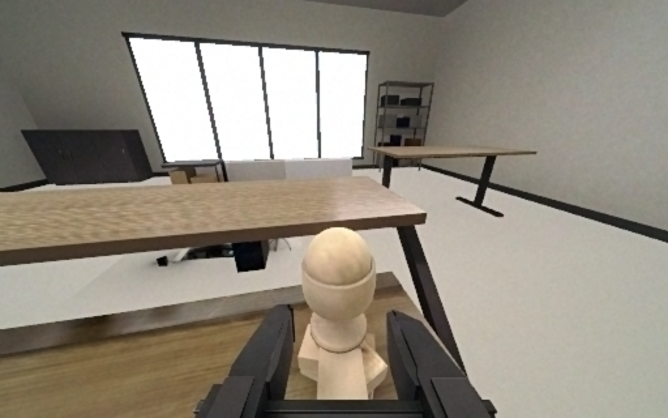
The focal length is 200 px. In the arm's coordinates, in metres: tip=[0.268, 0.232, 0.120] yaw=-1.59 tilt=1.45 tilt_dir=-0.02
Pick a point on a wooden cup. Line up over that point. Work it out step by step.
Wooden cup: at (347, 318)
Going straight down, the gripper lands at: (338, 367)
Error right in the image ≈ 0.005 m
Error up in the image ≈ 0.007 m
Image right, in the arm's axes = (cos(yaw), sin(yaw)) = (cos(-1.59), sin(-1.59)) = (-0.019, -1.000)
Image up, in the arm's axes = (-sin(yaw), cos(yaw)) = (1.000, -0.019)
Move = error right * image right + error up * image up = 0.005 * (-0.019, -1.000) + 0.007 * (1.000, -0.019) = (0.007, -0.005) m
New position = tip + move = (0.268, 0.232) + (0.007, -0.005) = (0.275, 0.227) m
Distance to move = sqrt(0.007^2 + (-0.005)^2) = 0.009 m
Lined up to begin with (within 0.02 m)? 0.009 < 0.02, so yes
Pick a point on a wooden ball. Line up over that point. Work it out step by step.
Wooden ball: at (338, 252)
Going straight down, the gripper lands at: (338, 367)
Error right in the image ≈ 0.000 m
Error up in the image ≈ 0.016 m
Image right, in the arm's axes = (cos(yaw), sin(yaw)) = (cos(-1.59), sin(-1.59)) = (-0.019, -1.000)
Image up, in the arm's axes = (-sin(yaw), cos(yaw)) = (1.000, -0.019)
Move = error right * image right + error up * image up = 0.000 * (-0.019, -1.000) + 0.016 * (1.000, -0.019) = (0.016, 0.000) m
New position = tip + move = (0.268, 0.232) + (0.016, 0.000) = (0.284, 0.232) m
Distance to move = sqrt(0.016^2 + 0.000^2) = 0.016 m
Lined up to begin with (within 0.02 m)? 0.016 < 0.02, so yes
